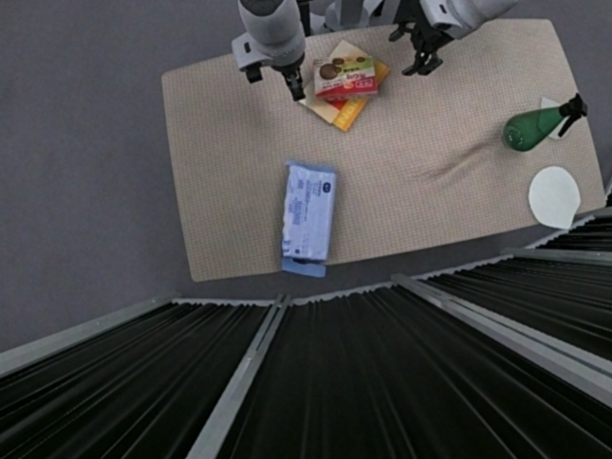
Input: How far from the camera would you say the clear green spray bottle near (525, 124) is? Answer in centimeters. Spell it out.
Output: Seventy-four centimetres
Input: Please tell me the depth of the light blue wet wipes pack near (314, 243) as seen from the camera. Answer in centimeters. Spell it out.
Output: Eighty-two centimetres
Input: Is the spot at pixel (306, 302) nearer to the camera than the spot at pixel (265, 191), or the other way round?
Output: The spot at pixel (265, 191)
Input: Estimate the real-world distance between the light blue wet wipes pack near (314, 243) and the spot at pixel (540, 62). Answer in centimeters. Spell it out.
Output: Eighty-six centimetres
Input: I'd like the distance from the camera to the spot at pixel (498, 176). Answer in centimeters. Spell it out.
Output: Eighty-eight centimetres
